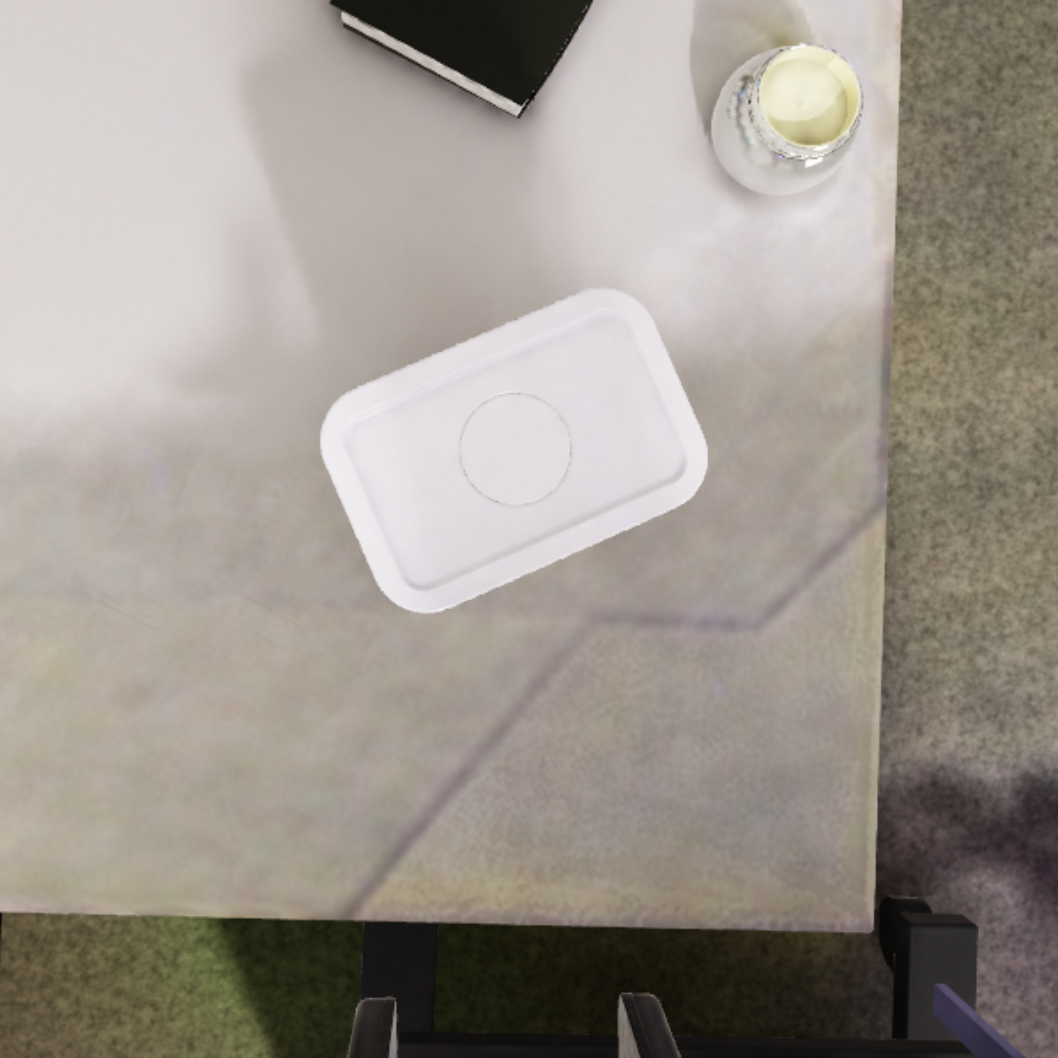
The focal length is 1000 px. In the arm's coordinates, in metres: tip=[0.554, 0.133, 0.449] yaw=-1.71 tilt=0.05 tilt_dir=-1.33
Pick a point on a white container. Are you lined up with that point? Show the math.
White container: pixel (489, 427)
Going straight down, the gripper lands at: (438, 650)
Error right in the picture ≈ 0.018 m
Error up in the picture ≈ 0.124 m
Picture right, in the arm's axes = (cos(yaw), sin(yaw)) = (cos(-1.71), sin(-1.71)) = (-0.139, -0.990)
Picture up, in the arm's axes = (-sin(yaw), cos(yaw)) = (0.990, -0.139)
Move = error right × picture right + error up × picture up = 0.018 × (-0.139, -0.990) + 0.124 × (0.990, -0.139) = (0.120, -0.035) m
Target = tip + move = (0.554, 0.133) + (0.120, -0.035) = (0.674, 0.098) m
Distance to move = √(0.120² + (-0.035)²) = 0.125 m
Lined up (within 0.02 m)? 0.125 ≥ 0.02, so no
